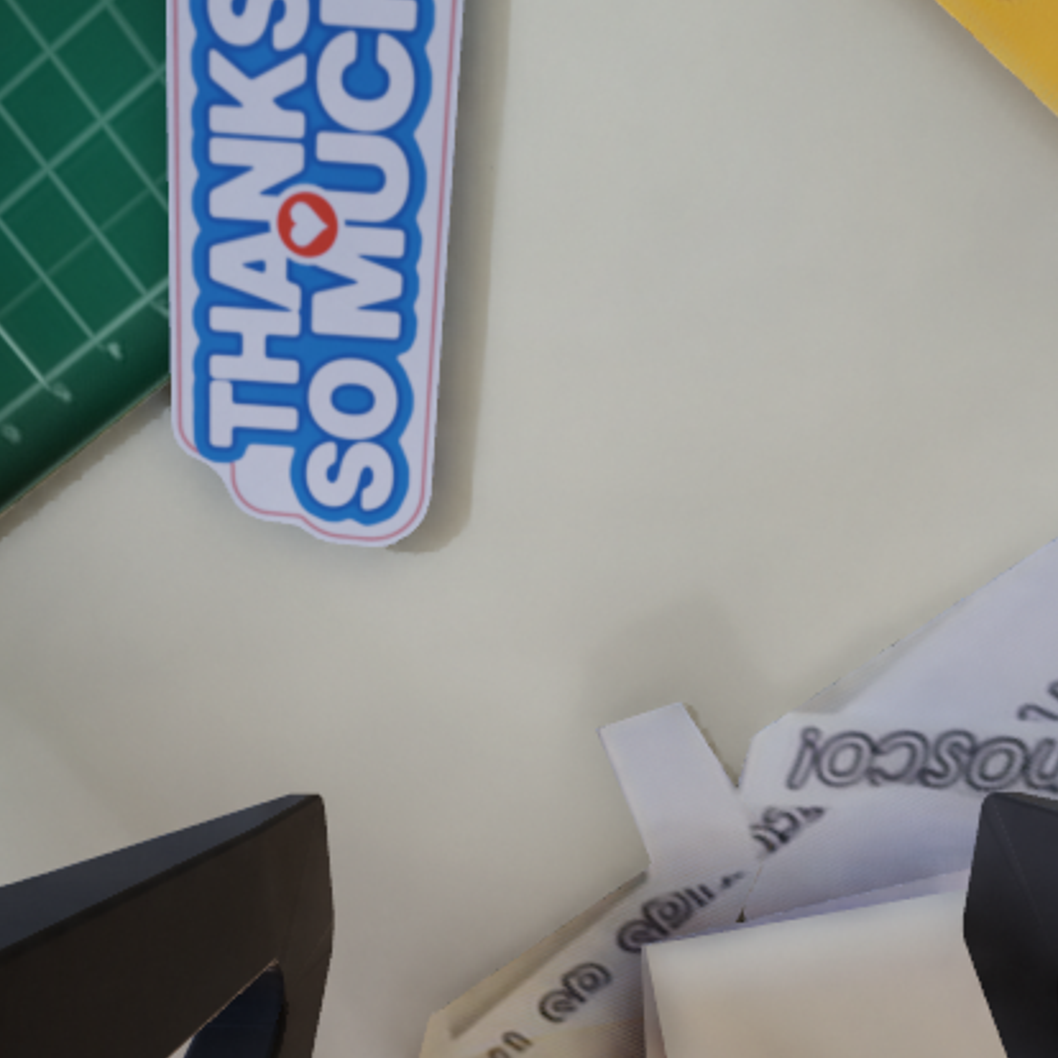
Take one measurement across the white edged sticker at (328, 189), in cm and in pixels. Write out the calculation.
True span ≈ 3.8 cm
Endpoints: (169, 180), (449, 197)
Apparent span = √((449 − 169)² + (197 − 180)²) = 281 px
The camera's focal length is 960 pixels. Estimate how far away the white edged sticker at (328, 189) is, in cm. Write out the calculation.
Distance from the camera = focal length × true span / apparent span = 960 × 3.8 / 281 = 13.0 cm
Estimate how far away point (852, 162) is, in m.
0.131
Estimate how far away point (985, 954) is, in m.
0.079
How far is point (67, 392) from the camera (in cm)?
13.8
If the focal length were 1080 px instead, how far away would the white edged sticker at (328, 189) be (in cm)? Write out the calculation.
Distance from the camera = focal length × true span / apparent span = 1080 × 3.8 / 281 = 14.6 cm
